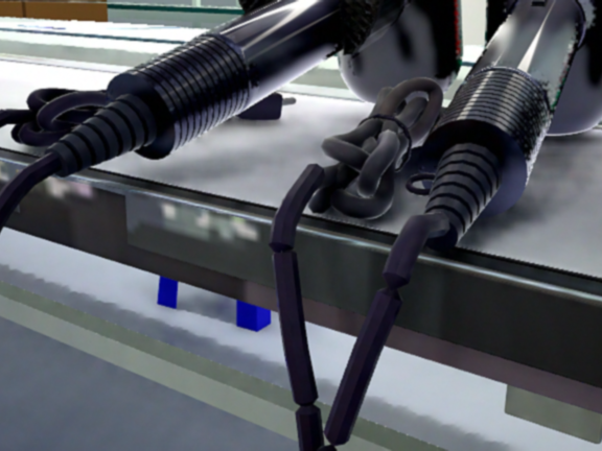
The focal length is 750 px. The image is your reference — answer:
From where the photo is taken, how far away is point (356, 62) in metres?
0.397

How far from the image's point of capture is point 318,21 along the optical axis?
0.321 metres

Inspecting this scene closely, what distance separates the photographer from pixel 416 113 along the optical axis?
29.9cm

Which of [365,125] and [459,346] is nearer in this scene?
[459,346]

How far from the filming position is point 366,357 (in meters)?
0.169

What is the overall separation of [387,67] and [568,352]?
0.798 feet

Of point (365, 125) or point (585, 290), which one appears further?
point (365, 125)

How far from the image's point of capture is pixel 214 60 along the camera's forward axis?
27.8 cm

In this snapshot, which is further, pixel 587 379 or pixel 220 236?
pixel 220 236

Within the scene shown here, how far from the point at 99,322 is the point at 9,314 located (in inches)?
7.70

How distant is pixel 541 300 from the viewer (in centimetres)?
17.4

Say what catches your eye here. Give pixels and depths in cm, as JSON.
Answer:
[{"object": "bundled power cord", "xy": [366, 160], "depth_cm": 21.8}, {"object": "hair dryer", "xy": [551, 79], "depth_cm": 25.6}]

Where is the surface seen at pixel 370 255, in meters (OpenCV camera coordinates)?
(0.019, 0.008, 0.202)

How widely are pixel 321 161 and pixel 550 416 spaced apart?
0.450 ft

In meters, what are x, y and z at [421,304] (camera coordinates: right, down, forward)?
(0.032, 0.021, 0.195)

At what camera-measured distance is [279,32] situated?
0.993 feet

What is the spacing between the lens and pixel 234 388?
0.975 meters

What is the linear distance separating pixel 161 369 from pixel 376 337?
0.928m
